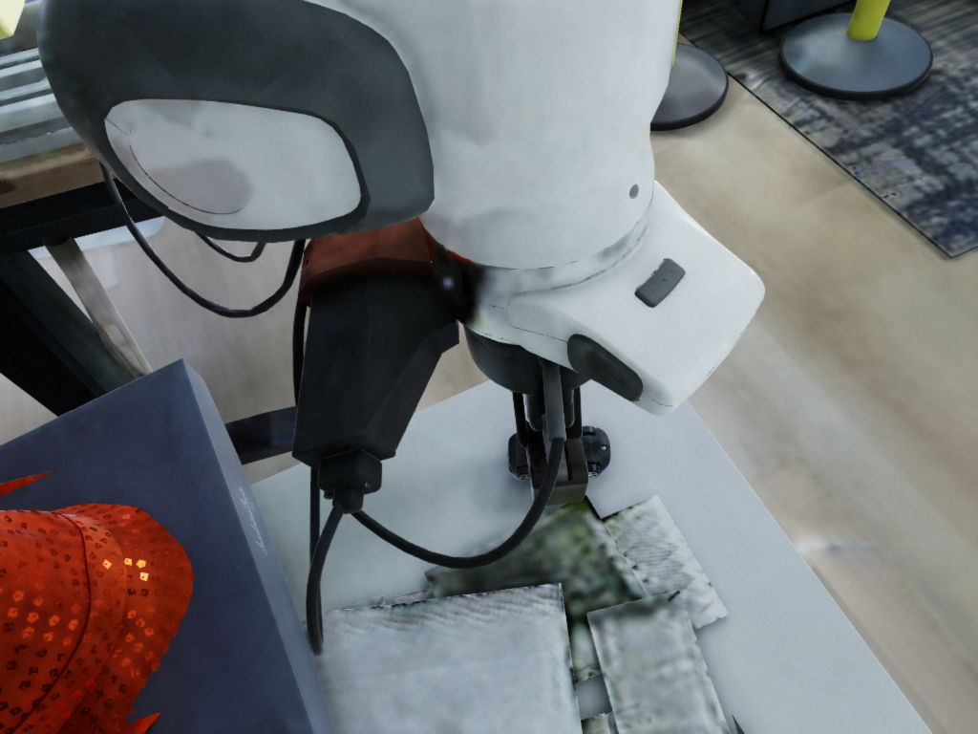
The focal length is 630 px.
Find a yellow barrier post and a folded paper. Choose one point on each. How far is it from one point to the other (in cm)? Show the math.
Yellow barrier post: at (814, 54), depth ≈ 153.5 cm
Folded paper: at (653, 632), depth ≈ 37.2 cm
Offset across the image ≈ 114.8 cm
Depth offset = 153.5 − 37.2 = 116.3 cm
Distance = √(offset across the image² + depth offset²) = √(114.8² + 116.3²) = 163.4 cm
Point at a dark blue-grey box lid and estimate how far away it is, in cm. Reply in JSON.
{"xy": [242, 663], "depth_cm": 33.3}
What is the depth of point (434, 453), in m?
0.460
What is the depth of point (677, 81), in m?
1.530
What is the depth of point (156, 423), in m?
0.421
